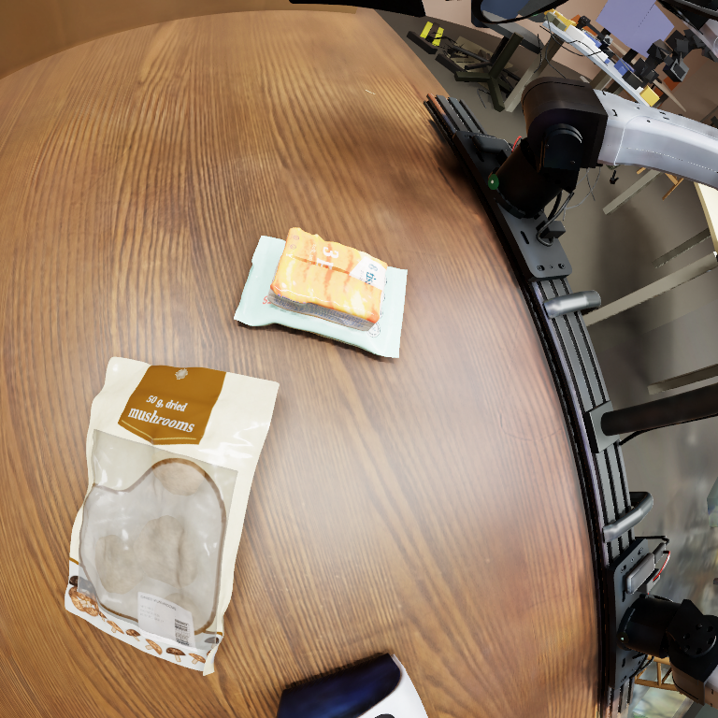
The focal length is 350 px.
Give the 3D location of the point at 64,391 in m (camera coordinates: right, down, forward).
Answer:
(-0.225, 0.025, 0.202)

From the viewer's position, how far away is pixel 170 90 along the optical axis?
0.987ft

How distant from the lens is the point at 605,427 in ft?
0.897

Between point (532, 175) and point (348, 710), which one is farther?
point (532, 175)

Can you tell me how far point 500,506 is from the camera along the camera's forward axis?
0.861 ft

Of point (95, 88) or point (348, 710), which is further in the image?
point (95, 88)

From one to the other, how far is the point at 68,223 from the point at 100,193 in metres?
0.043

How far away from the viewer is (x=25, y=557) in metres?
0.155

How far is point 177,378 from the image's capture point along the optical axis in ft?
0.684

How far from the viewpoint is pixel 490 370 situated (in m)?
0.294

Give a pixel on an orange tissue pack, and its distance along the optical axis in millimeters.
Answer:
(321, 264), 226 millimeters

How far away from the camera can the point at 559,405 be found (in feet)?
1.000

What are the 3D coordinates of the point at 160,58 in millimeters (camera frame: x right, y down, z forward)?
(-286, -432, 316)

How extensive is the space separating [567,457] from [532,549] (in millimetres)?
95

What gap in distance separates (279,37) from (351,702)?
765 millimetres

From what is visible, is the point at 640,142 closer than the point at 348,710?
No

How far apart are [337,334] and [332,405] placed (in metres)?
0.051

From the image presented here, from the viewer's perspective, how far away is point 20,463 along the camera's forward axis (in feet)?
0.575
